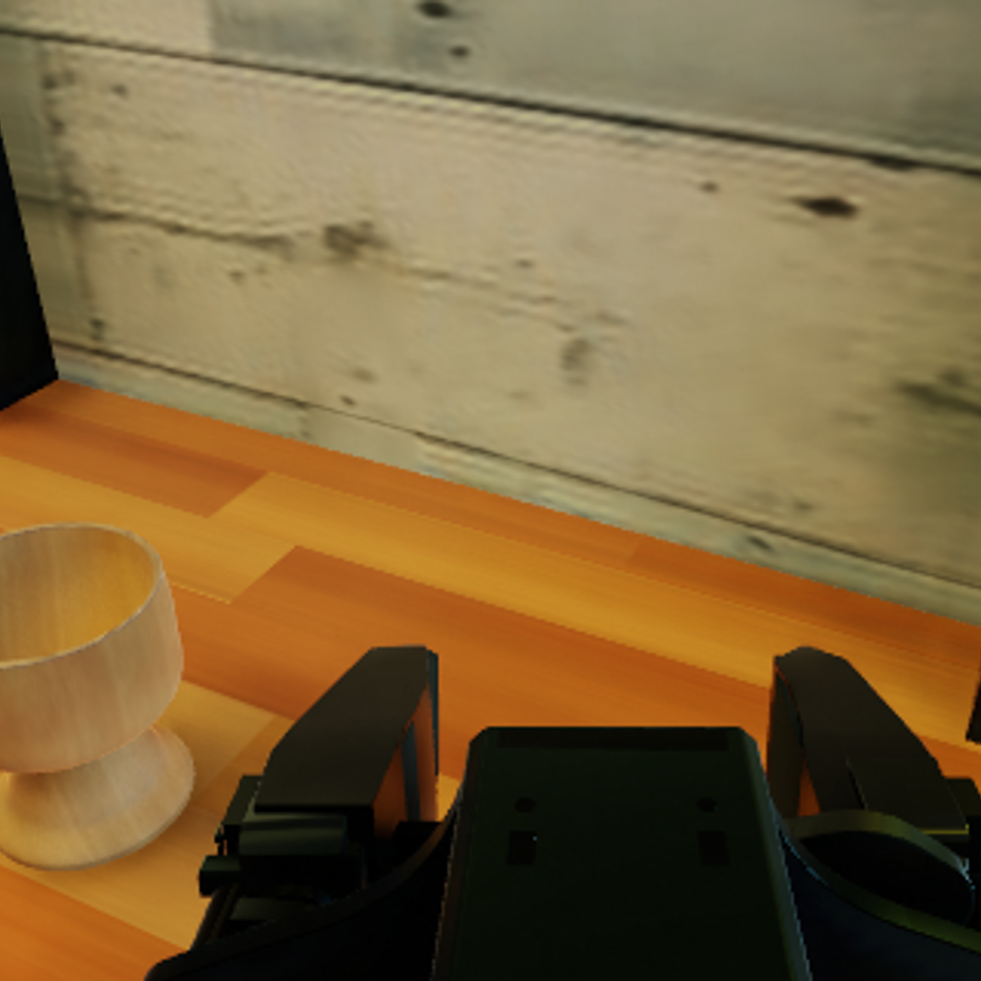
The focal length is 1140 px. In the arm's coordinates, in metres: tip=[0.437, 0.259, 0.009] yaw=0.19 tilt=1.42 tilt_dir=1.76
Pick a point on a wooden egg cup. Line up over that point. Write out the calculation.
Wooden egg cup: pixel (62, 697)
Going straight down, the gripper lands at: (587, 950)
Offset right in the picture: about -0.097 m
Offset up in the picture: about 0.015 m
Picture right, in the arm's axes = (cos(yaw), sin(yaw)) = (cos(0.19), sin(0.19)) = (0.982, 0.189)
Picture up, in the arm's axes = (-sin(yaw), cos(yaw)) = (-0.189, 0.982)
Move = offset right * picture right + offset up * picture up = -0.097 * (0.982, 0.189) + 0.015 * (-0.189, 0.982) = (-0.098, -0.004) m
Goal = tip + move = (0.437, 0.259) + (-0.098, -0.004) = (0.339, 0.255) m
Length of the move = sqrt((-0.098)^2 + (-0.004)^2) = 0.098 m
Lined up to begin with (within 0.02 m)? 0.098 >= 0.02, so no
